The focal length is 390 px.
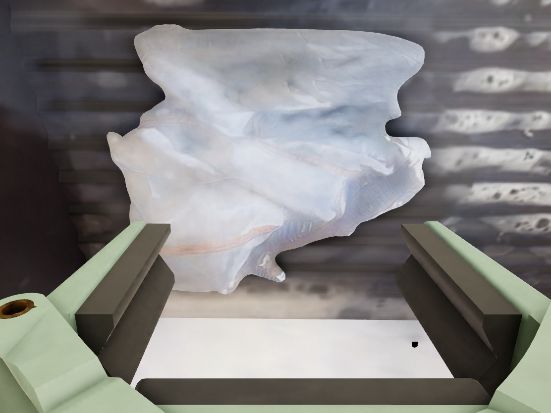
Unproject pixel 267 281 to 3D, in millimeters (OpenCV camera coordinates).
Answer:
(-5, 48, 251)

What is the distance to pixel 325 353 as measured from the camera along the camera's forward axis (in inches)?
10.57

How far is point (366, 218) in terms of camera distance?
21.3cm

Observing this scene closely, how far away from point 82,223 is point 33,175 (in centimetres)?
4.2

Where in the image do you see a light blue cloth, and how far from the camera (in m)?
[279,98], 0.168 m

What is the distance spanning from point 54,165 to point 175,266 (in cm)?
9.3

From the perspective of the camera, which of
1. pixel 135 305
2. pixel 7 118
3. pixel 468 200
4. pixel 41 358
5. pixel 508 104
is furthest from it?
pixel 468 200

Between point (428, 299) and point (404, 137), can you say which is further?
point (404, 137)

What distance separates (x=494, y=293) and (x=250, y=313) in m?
0.195

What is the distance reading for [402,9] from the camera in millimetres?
181

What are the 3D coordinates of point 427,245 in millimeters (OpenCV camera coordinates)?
(42, 11, 109)

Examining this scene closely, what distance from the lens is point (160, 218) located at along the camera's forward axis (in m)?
0.181

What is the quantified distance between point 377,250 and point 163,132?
14.5 cm

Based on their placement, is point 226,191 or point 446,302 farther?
point 226,191

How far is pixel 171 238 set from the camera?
182 millimetres

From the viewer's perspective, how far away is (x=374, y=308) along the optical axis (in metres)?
0.262

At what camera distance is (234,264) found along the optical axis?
7.68 inches

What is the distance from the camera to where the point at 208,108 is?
0.165 meters
